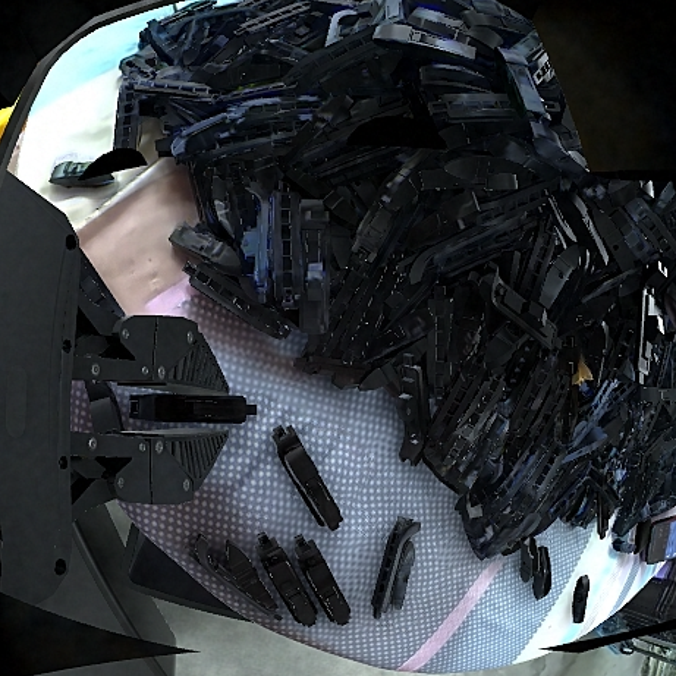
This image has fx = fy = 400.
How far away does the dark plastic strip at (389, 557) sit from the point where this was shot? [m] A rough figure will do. 0.24
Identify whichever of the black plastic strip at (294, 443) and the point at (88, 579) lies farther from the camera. point at (88, 579)
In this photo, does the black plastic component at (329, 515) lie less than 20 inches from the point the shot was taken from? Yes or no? Yes.
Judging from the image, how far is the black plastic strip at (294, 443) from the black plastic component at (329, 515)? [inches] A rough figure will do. 2
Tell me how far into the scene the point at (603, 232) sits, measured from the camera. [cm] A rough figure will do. 21
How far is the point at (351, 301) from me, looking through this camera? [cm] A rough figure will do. 24
